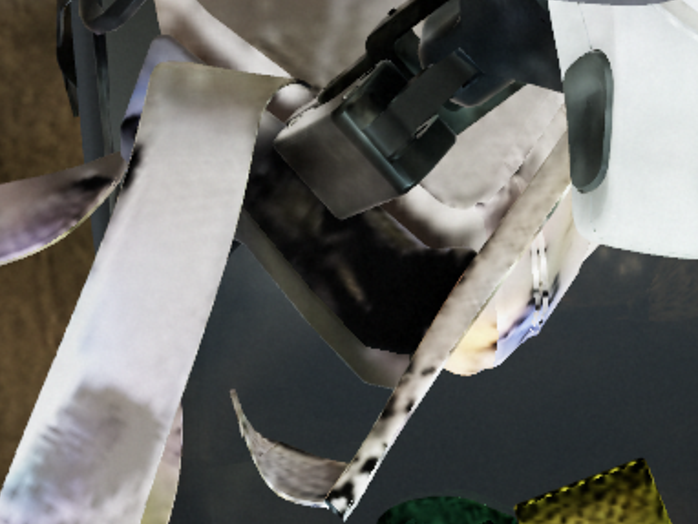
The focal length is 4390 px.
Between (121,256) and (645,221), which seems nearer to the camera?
(645,221)

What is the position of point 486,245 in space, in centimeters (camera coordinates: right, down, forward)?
(3.6, -0.4, 115.2)

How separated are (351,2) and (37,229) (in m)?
0.105

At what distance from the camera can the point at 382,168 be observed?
1083 millimetres

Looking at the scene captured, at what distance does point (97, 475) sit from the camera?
108.6 centimetres

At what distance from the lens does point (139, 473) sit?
1086 millimetres

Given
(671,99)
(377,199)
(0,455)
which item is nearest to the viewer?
(671,99)

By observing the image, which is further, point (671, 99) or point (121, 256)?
point (121, 256)

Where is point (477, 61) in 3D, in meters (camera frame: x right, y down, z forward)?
(0.032, -0.050, 1.083)

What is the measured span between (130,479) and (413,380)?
0.280 ft

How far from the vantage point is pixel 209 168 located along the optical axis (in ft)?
3.664

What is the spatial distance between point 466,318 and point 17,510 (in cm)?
13.3

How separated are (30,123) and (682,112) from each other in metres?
1.198

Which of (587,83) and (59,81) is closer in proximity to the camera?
(587,83)

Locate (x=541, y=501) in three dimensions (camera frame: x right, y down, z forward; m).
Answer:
(0.070, 0.087, 1.595)

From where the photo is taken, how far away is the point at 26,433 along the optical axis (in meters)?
1.089

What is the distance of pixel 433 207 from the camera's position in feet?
3.807

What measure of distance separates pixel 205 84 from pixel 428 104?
0.249 feet

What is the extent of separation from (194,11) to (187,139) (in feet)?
0.270

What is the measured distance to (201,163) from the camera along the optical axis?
1.118m

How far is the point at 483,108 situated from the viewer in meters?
1.120

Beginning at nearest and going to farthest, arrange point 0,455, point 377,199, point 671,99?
point 671,99 < point 377,199 < point 0,455

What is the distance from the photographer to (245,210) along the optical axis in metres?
1.166
